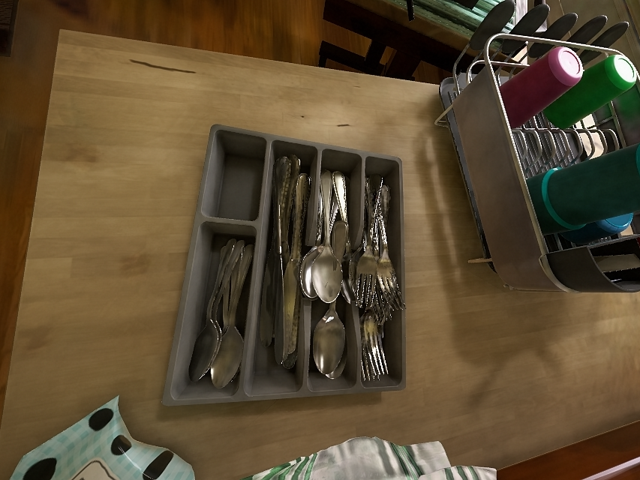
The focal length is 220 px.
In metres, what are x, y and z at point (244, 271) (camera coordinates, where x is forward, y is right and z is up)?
(0.283, -0.092, -0.039)

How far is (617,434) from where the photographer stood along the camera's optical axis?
0.672 feet

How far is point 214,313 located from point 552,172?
0.454 m

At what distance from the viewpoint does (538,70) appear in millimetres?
291

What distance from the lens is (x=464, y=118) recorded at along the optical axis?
0.317 metres

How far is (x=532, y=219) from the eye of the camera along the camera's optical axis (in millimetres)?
243

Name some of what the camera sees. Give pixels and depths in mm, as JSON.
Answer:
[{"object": "grey utensil holder", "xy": [572, 261], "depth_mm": 217}, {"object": "pink cup", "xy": [544, 75], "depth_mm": 286}, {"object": "spoon", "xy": [320, 265], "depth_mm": 299}, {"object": "dish rack", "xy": [504, 226], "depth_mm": 276}, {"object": "knife", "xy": [266, 312], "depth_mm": 287}, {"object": "teal cup", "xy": [556, 193], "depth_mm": 251}]

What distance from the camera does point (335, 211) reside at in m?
0.326

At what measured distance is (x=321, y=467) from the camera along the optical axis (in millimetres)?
168

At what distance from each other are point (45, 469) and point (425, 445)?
1.078ft

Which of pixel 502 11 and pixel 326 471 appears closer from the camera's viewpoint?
pixel 326 471

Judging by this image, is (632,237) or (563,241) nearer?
(632,237)

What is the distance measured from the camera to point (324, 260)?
0.302 metres

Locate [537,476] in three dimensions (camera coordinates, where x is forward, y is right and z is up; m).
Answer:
(0.176, 0.184, -0.200)

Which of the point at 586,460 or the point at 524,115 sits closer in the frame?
the point at 586,460

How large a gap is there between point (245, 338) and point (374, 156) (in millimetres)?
281

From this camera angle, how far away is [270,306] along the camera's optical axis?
28.6cm

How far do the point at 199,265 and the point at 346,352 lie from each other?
0.208 meters
